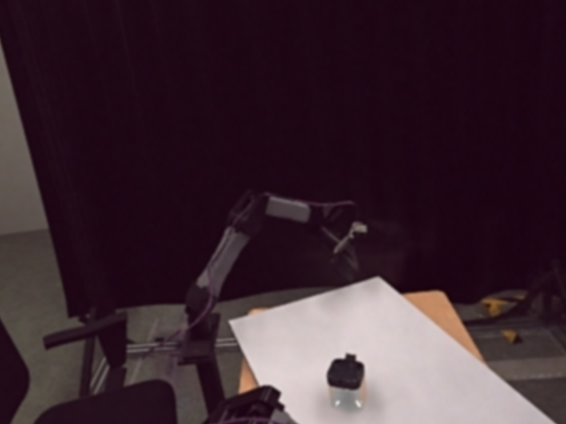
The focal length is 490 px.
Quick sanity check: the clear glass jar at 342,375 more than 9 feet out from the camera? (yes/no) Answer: No.
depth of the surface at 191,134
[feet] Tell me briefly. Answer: Depth: 8.6 feet.
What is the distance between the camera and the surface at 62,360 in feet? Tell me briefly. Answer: Around 8.4 feet.
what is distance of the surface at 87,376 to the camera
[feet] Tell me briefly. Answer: Somewhere near 7.2 feet.
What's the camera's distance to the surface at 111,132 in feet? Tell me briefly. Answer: Its depth is about 8.8 feet.
